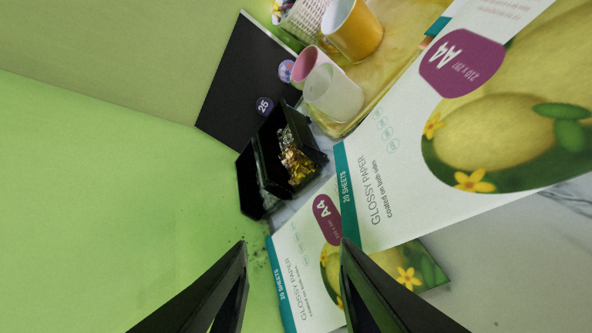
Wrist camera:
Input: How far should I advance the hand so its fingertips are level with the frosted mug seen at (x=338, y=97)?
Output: Looks like 29.0 cm.
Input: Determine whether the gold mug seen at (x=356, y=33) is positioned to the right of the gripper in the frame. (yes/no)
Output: yes
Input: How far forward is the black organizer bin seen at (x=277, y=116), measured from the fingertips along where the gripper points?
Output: The black organizer bin seen at (x=277, y=116): 44.7 cm.
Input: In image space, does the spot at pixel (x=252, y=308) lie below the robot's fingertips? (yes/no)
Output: Yes.
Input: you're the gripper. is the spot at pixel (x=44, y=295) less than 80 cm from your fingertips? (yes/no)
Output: yes
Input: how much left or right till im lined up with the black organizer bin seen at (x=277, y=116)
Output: For the black organizer bin seen at (x=277, y=116): 3.6 cm left.
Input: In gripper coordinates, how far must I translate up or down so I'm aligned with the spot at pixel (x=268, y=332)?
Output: The TCP, moving up or down in the gripper frame to center on the spot at pixel (x=268, y=332), needs to go 35.2 cm down.
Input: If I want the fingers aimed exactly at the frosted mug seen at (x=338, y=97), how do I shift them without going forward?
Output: Correction is 8.8 cm right and 6.5 cm up.
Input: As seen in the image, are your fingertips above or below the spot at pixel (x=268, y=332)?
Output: In the image, the fingertips are above the spot at pixel (x=268, y=332).
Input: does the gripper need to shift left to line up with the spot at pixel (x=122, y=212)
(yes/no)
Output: yes
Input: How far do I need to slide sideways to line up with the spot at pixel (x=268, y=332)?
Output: Probably 4.7 cm left.
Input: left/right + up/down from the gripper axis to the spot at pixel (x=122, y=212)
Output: Aligning the claw with the spot at pixel (x=122, y=212) in gripper coordinates takes 32.2 cm left and 13.8 cm down.
